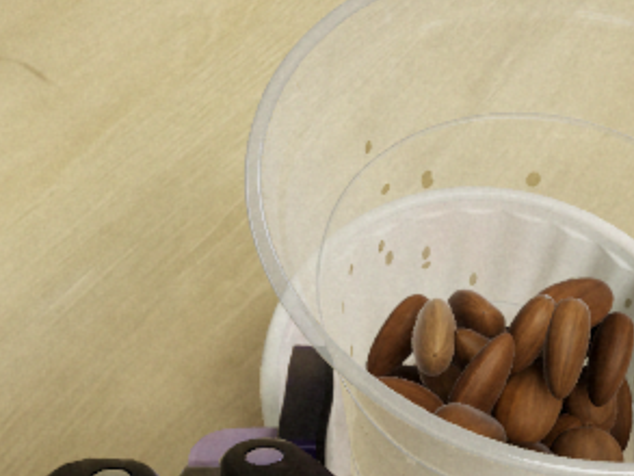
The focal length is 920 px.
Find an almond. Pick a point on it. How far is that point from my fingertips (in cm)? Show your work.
Where the fingertips would meet: pixel (530, 384), depth: about 17.3 cm
Almond: pixel (544, 325), depth: about 19.4 cm
Forward = object depth - fingertip depth = 19.4 - 17.3 = 2.1 cm
Right of the fingertips: about 0.6 cm
Down from the fingertips: about -1.0 cm
Distance = sqrt(forward^2 + right^2 + down^2) = sqrt(2.1^2 + 0.6^2 + (-1.0)^2) = 2.4 cm
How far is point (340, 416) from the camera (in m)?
0.26
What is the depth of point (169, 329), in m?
0.32
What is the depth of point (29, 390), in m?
0.30
